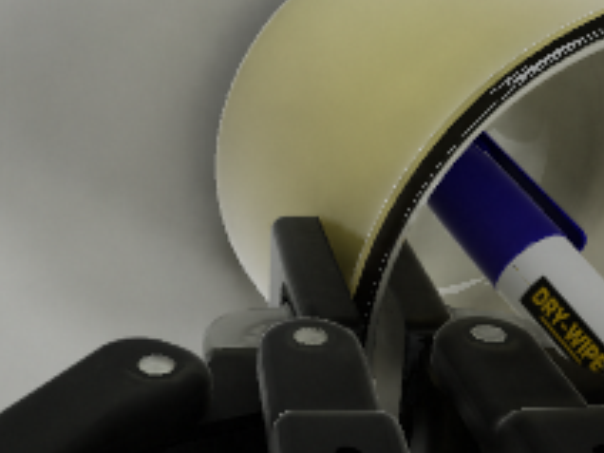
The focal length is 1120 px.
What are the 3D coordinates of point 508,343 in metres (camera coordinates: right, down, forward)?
(0.023, 0.013, 0.130)

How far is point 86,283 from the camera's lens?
0.227m

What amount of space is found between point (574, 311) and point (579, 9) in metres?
0.057

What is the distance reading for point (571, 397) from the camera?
120 mm

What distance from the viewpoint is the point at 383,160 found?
6.24 inches

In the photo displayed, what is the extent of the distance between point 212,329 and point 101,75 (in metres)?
0.087

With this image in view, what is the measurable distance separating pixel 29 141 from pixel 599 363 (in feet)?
0.360

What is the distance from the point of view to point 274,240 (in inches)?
6.49

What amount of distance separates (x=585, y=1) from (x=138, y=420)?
0.090 m

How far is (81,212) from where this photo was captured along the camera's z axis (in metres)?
0.221

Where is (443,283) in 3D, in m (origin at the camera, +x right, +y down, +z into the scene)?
(0.030, 0.012, 0.249)

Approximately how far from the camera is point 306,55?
192 mm

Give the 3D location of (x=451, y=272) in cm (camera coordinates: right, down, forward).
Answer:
(3.2, 1.0, 24.9)

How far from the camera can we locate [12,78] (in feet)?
0.672

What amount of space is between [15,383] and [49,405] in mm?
123

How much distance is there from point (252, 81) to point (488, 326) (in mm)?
88

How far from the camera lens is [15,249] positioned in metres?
0.218

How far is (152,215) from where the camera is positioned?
0.227 metres
